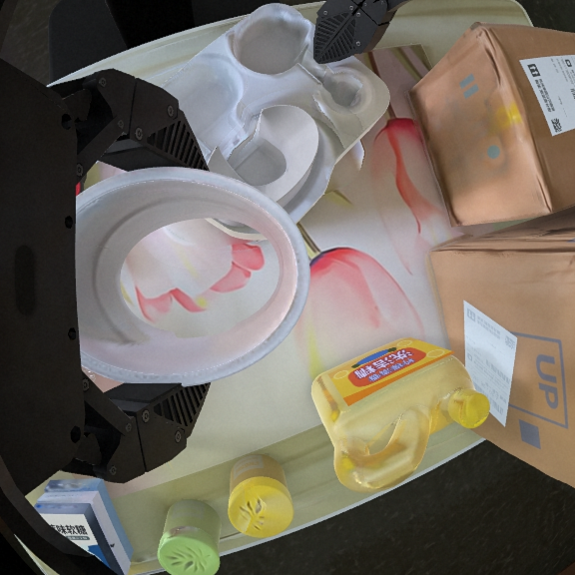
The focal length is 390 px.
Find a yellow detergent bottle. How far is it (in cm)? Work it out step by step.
Location: (379, 413)
Edges: (331, 441), (471, 378)
Size in pixels = sqrt((471 - 331)**2 + (441 - 378)**2) = 154 px
Real size ~ 12.7 cm
Distance = focal length * real size / size in pixels = 390 * 12.7 / 154 = 32.2 cm
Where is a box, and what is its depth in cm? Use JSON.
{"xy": [59, 487], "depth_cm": 31.5}
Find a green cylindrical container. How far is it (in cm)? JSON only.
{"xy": [176, 518], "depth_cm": 33.2}
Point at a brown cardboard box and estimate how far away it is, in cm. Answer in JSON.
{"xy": [528, 126], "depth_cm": 28.3}
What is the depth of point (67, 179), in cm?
6.7
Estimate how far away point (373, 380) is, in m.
0.33
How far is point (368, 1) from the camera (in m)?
0.27
